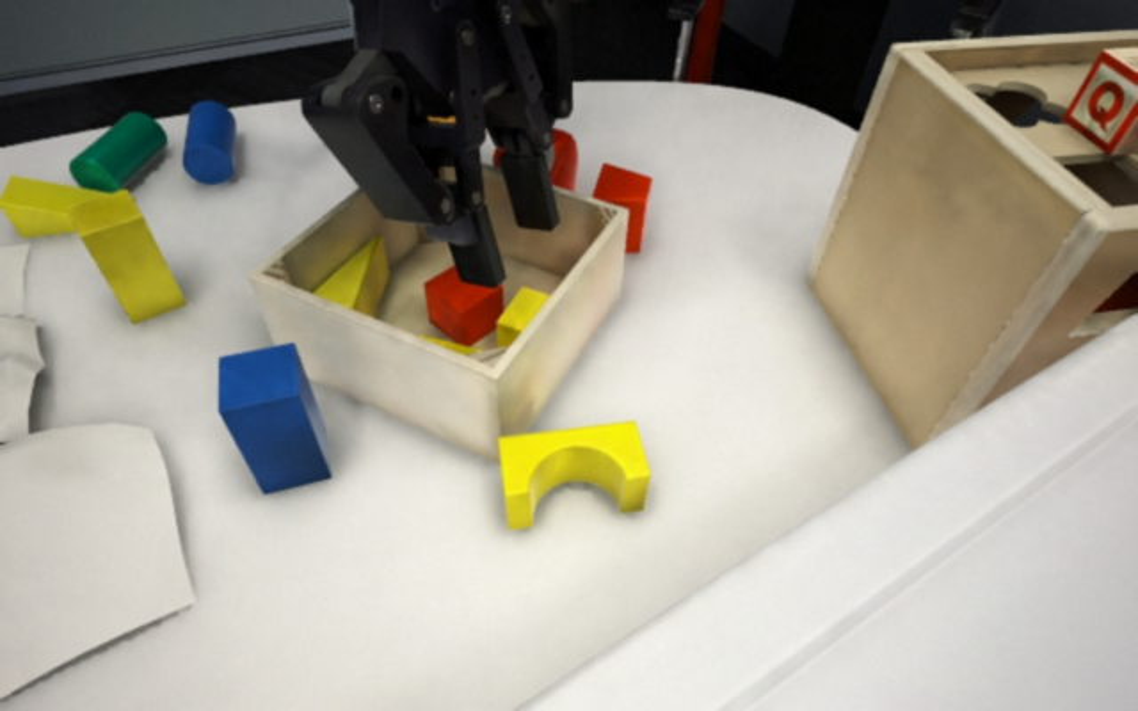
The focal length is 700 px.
- Actual length of the yellow block at (132, 242), please.
- Approx. 66 mm.
- Not the length, the width: how wide is the upright blue block at (290, 438)?
- Approx. 37 mm.
- Estimate the real-world distance between the yellow block at (132, 242) and the green cylinder at (123, 150).
- Approx. 144 mm.
